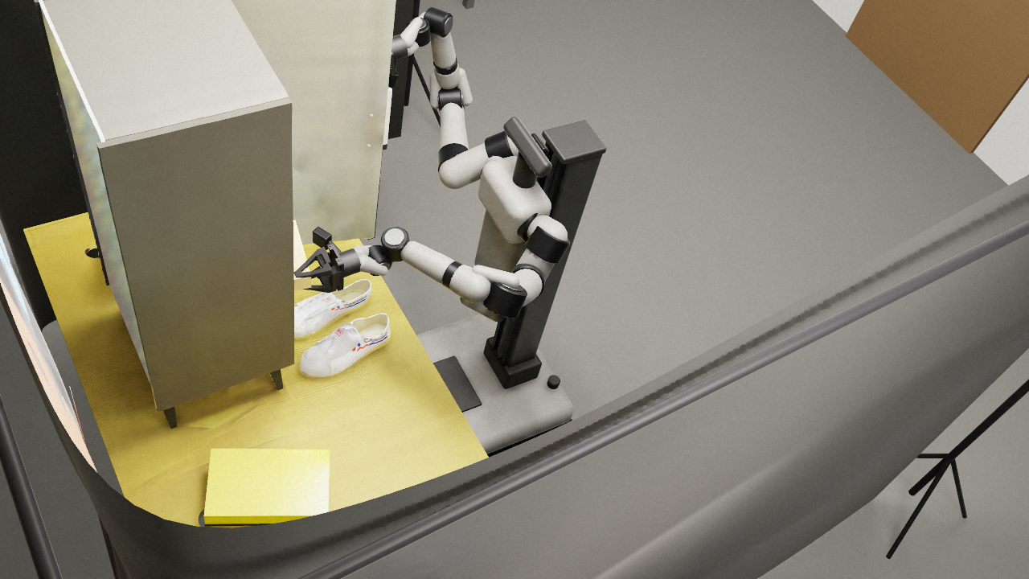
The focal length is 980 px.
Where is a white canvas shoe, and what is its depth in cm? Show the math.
Location: (374, 332)
Opposite edges: (303, 375), (388, 317)
Apparent size = √((388 − 303)² + (375 − 317)²) = 103 px
Real size ≈ 26.2 cm
Distance = focal length × real size / apparent size = 980 × 26.2 / 103 = 249.3 cm
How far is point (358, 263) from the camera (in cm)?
221.3
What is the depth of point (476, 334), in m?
3.284
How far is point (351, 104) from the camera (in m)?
2.199
